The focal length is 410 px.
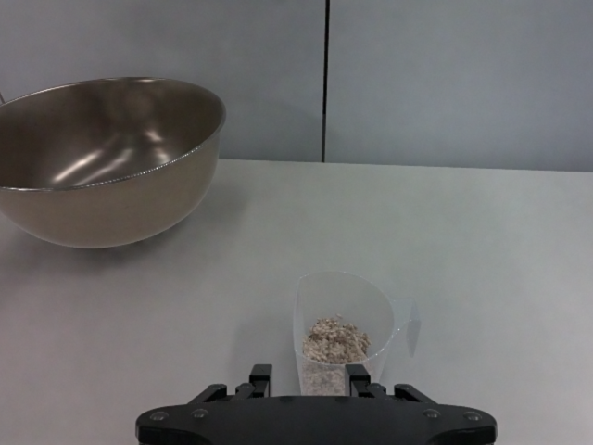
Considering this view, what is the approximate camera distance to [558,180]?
1.604 feet

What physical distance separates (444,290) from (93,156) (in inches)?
15.17

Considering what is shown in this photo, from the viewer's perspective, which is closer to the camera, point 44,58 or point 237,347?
point 237,347

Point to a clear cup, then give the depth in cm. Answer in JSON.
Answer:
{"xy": [356, 291], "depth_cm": 27.0}

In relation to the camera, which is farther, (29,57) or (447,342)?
(29,57)

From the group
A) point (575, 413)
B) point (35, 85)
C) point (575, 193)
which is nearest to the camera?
point (575, 413)

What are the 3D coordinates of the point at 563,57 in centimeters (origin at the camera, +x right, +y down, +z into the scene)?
(28.6, -17.6, 43.9)

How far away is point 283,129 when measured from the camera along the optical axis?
50.7 cm

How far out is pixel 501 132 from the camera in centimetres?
49.4

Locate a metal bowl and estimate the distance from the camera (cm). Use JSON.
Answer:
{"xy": [114, 158], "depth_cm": 45.9}

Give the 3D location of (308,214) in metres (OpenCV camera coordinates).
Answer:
(0.013, -0.008, 0.440)

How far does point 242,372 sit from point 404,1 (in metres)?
0.38

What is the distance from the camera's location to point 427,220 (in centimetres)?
43.0

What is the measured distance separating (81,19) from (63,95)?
0.10m

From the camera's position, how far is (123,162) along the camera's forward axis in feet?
1.51

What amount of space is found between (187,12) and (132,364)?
0.35 meters

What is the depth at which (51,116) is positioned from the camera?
0.42 metres

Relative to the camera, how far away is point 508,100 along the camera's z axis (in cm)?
47.0

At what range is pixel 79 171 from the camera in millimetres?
440
